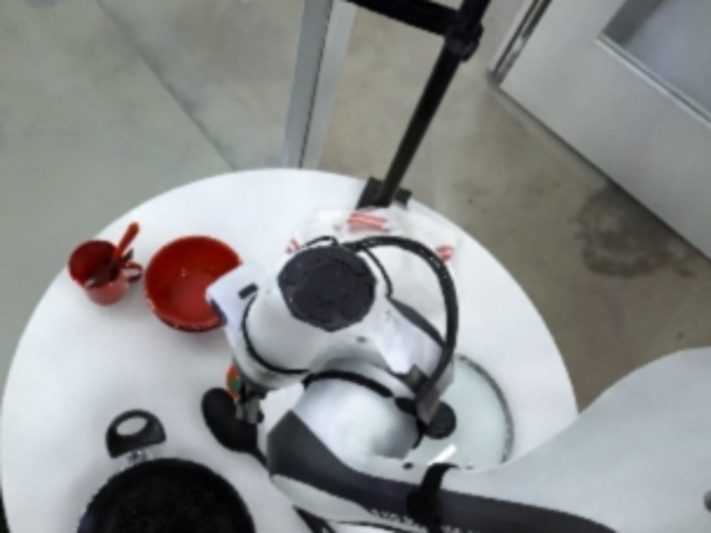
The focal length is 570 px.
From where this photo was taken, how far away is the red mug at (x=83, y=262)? about 0.88 m
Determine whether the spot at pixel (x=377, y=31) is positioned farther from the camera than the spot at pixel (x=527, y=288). yes
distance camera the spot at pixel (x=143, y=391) about 0.84 m
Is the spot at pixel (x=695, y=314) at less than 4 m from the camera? yes
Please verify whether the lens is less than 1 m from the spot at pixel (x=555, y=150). no
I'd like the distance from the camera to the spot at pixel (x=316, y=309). about 0.41 m
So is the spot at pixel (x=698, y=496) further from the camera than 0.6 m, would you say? no
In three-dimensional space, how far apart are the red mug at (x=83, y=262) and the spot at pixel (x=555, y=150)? about 1.71 m
